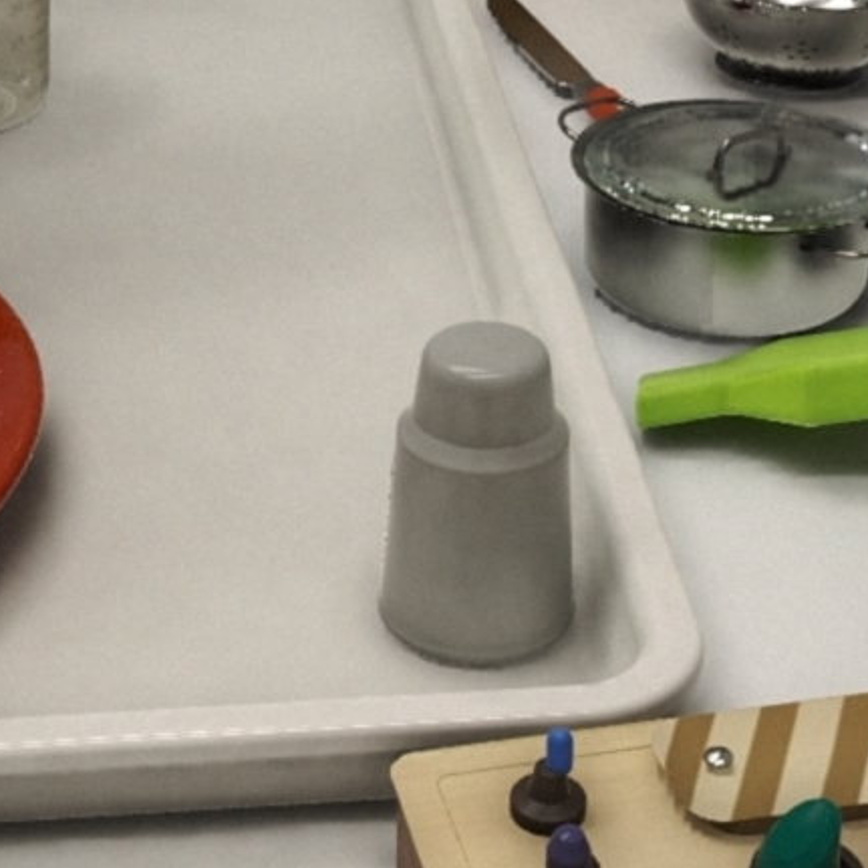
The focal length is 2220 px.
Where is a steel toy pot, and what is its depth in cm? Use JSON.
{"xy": [709, 299], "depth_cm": 64.5}
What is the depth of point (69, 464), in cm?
57.3
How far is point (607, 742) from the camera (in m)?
0.449
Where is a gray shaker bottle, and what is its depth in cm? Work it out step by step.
Location: (488, 572)
Edge pixels: (387, 528), (571, 536)
Size in pixels = sqrt((571 - 387)^2 + (536 - 528)^2) = 184 px
Actual size: about 4.2 cm
Distance from the camera = focal length * actual size / size in pixels = 2220 * 4.2 / 184 = 50.7 cm
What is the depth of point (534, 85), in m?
0.814
